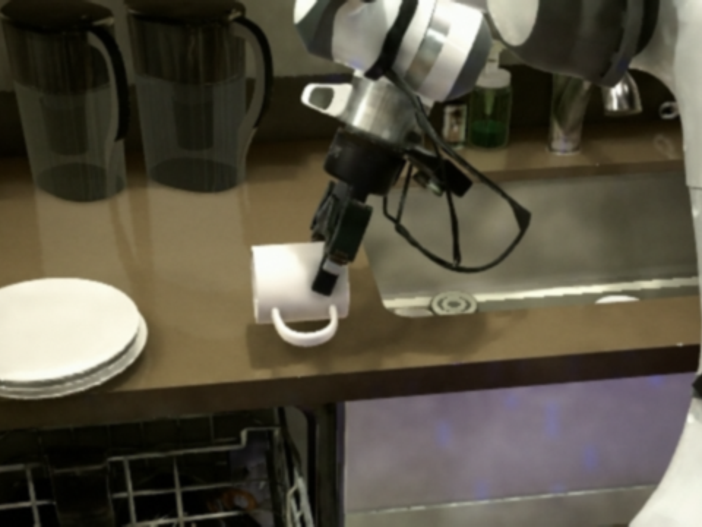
camera proximity the white mug at (284, 296) vs the water pitcher at (69, 120): the white mug
camera proximity the spot at pixel (123, 73) vs the white plate at (32, 335): the white plate at (32, 335)
camera proximity the spot at pixel (401, 267) vs the spot at pixel (341, 354): the spot at pixel (341, 354)
camera proximity the spot at pixel (457, 245) vs the spot at pixel (41, 507): the spot at pixel (457, 245)
